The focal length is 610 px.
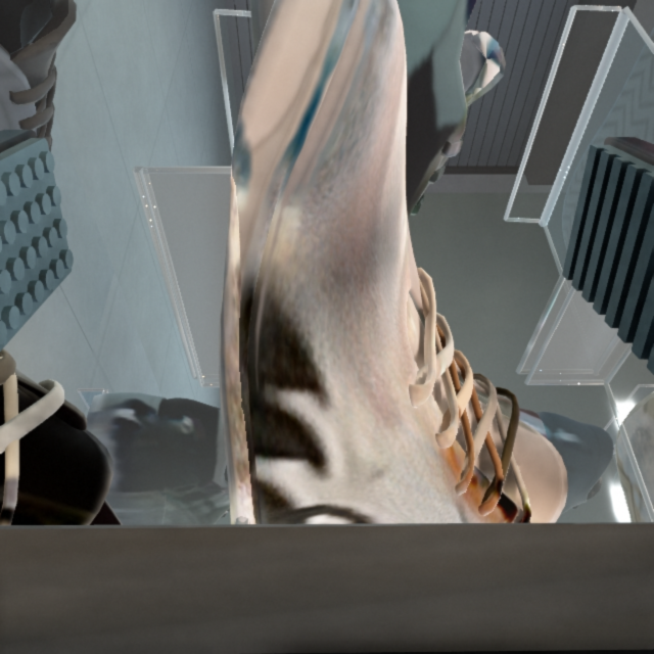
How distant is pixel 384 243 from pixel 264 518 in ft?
0.203

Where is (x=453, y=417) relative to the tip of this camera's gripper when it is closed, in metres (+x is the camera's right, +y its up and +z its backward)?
(0.032, -0.047, -0.039)

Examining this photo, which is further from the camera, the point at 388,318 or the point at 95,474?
the point at 95,474

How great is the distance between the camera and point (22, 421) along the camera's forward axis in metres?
0.163

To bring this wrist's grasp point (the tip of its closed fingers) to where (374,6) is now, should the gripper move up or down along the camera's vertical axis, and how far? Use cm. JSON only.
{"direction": "up", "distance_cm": 2.5}

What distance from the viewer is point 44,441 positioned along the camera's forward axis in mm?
169

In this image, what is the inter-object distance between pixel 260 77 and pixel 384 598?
8.4 centimetres

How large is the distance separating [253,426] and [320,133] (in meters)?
0.051

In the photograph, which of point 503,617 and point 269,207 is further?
point 269,207

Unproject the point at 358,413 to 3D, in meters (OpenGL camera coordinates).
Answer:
(0.006, -0.016, -0.115)

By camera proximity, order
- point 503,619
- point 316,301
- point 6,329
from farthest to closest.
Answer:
point 316,301 → point 6,329 → point 503,619

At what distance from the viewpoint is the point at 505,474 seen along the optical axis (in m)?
0.186

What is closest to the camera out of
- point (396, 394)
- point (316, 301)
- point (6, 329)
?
point (6, 329)

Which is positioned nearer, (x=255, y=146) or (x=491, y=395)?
(x=255, y=146)

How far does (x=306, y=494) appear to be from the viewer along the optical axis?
123mm

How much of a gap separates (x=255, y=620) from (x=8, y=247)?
2.97 inches

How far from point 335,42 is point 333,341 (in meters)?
0.047

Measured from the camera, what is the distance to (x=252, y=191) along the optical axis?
0.093 meters

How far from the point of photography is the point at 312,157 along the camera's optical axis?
92 millimetres

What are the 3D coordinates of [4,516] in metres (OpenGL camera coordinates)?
(-0.079, -0.046, -0.148)

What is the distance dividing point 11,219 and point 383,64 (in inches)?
2.30

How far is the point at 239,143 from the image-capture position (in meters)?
0.091

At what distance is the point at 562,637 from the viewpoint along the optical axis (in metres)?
0.020

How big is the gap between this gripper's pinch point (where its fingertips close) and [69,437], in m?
0.120

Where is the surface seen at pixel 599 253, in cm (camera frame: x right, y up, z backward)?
(4.1, 1.1, -9.1)

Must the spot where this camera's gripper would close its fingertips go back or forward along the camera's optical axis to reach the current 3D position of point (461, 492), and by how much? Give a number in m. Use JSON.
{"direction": "forward", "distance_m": 0.053}

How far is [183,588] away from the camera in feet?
0.069
